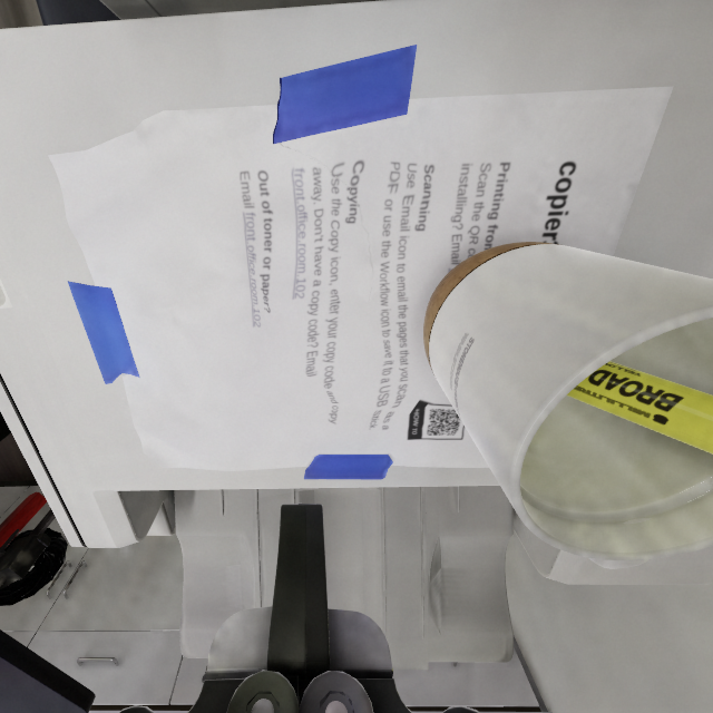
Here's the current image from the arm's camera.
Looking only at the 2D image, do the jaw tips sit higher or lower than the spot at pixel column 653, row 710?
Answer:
higher
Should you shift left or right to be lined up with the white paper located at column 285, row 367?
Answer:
left
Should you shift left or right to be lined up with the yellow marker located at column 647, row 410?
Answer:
right
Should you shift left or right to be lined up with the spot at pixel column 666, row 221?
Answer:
right
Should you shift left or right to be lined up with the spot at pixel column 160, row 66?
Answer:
left
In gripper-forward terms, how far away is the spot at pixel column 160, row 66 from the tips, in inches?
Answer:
roughly 5 in
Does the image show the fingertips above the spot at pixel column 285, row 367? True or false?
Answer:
false
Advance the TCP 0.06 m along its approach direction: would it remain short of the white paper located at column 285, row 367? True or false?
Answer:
true
